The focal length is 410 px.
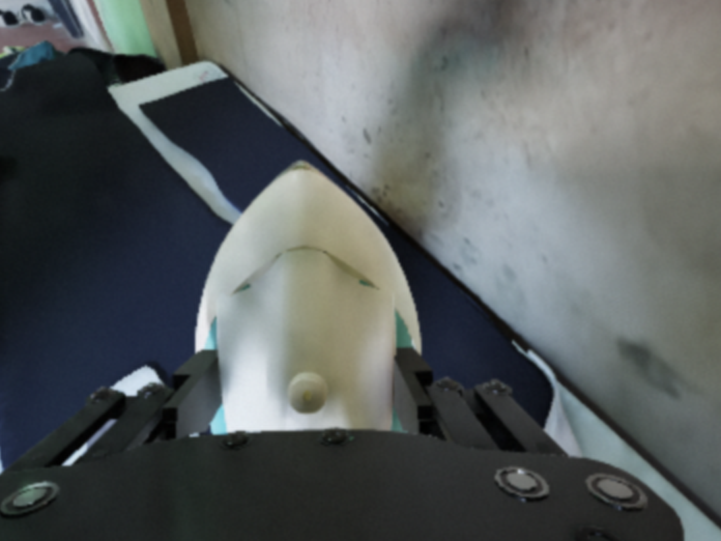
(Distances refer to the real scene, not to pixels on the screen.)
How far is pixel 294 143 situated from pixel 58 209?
30.0cm

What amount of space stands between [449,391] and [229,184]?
1.494ft

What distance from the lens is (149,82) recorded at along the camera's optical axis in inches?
24.92

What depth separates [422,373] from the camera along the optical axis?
0.344 feet

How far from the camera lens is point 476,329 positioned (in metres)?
0.388

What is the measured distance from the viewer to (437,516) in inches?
1.89

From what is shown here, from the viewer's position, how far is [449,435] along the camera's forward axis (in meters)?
0.076

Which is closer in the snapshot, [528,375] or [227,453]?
[227,453]

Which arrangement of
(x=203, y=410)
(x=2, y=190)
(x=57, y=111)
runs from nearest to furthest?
(x=203, y=410) < (x=2, y=190) < (x=57, y=111)

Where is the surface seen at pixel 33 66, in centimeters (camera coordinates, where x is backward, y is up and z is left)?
(-59.8, 33.5, 53.7)

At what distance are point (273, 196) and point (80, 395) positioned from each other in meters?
0.337

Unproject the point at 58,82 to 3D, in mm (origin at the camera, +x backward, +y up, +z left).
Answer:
(-582, 299, 479)

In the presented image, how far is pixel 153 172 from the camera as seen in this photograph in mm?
493

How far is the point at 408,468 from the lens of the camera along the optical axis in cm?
5.6

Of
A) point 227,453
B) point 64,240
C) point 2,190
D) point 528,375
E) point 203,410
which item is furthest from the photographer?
point 2,190

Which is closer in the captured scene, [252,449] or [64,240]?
[252,449]

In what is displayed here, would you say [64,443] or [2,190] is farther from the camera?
[2,190]

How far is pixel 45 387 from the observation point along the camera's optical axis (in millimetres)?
327

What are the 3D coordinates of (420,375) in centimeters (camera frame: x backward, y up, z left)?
(-10.5, -2.6, -1.4)

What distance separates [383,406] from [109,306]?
36.4 centimetres

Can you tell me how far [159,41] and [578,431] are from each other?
100.0 centimetres

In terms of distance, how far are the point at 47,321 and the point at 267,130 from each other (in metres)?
0.356

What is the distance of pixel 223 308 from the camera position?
10.7 centimetres
